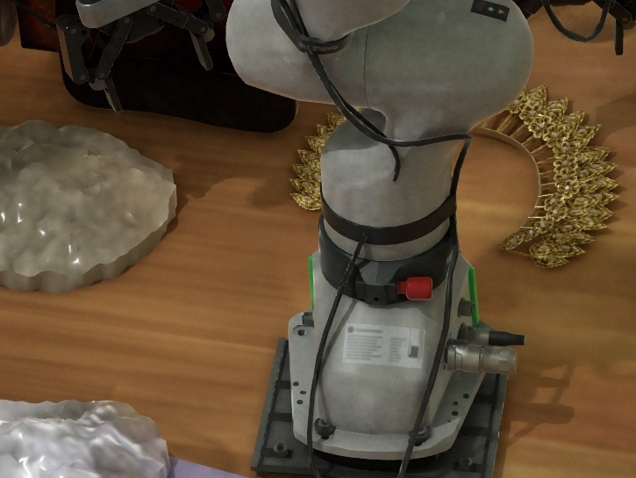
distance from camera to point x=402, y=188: 303 centimetres.
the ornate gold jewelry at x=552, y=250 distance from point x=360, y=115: 43 centimetres.
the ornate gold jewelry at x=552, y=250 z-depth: 332 centimetres.
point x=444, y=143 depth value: 300 centimetres.
